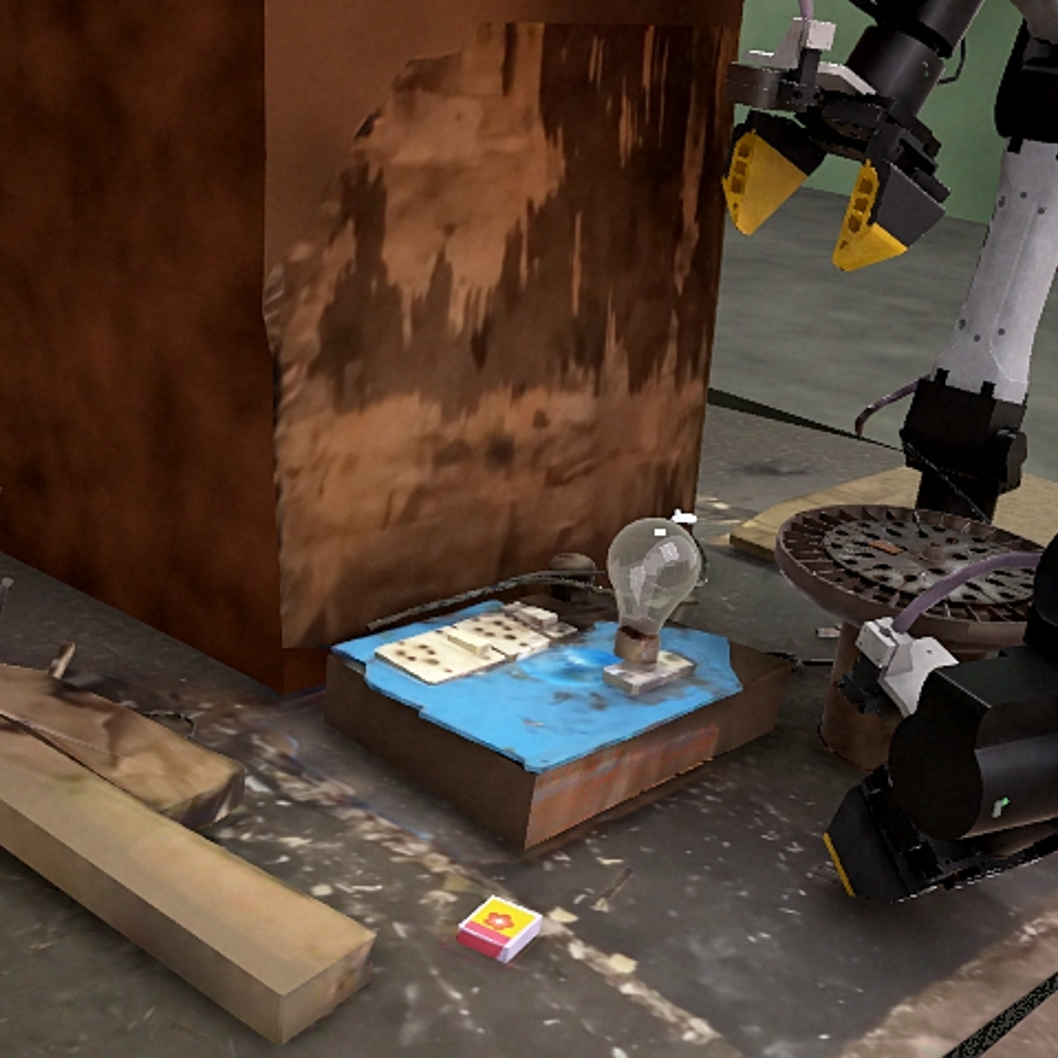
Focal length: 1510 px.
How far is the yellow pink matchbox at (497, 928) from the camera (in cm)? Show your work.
Real size ≈ 3.2 cm
Endpoints: (469, 916), (528, 941)
Apparent size = √((528 - 469)² + (941 - 916)²) = 64 px
Depth = focal length · real size / apparent size = 1510 · 3.2 / 64 = 75.5 cm
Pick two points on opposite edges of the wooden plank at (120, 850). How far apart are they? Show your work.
Real size ≈ 6.3 cm
Endpoints: (88, 907), (147, 804)
Apparent size = √((147 - 88)² + (907 - 804)²) = 119 px
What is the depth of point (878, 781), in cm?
75.4
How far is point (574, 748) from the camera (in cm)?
83.3
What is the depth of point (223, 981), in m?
0.68
